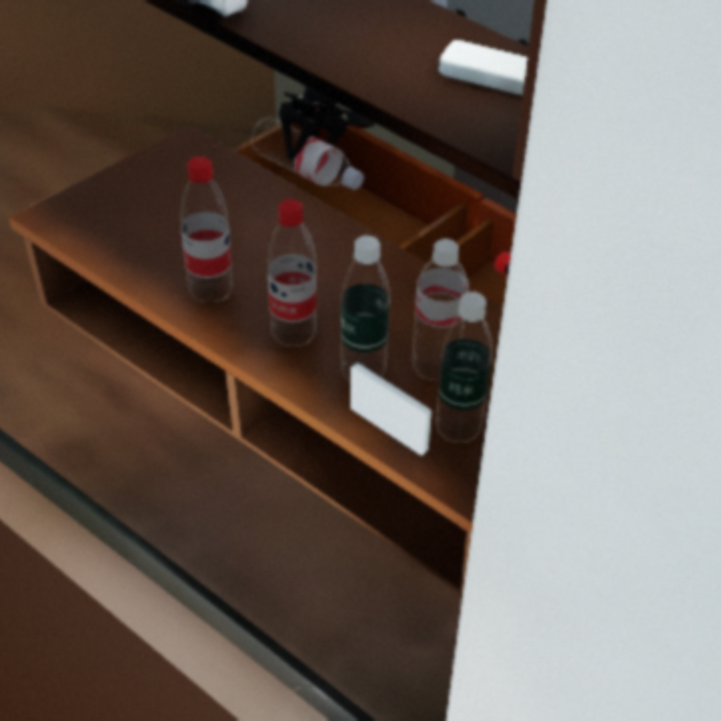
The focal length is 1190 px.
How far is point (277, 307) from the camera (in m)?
1.585
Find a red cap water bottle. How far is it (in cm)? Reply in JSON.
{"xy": [205, 243], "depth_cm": 160.1}
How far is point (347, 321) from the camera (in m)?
1.517
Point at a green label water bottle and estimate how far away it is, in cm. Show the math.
Position in the image: (465, 335)
Edges: (438, 377), (488, 382)
Size in the image = √((488 - 438)² + (382 - 377)²) = 50 px
Physical size ≈ 6.2 cm
Depth = focal length · physical size / size in the image = 1190 · 6.2 / 50 = 147.6 cm
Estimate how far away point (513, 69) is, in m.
1.197
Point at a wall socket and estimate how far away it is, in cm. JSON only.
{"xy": [405, 427], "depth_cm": 142.3}
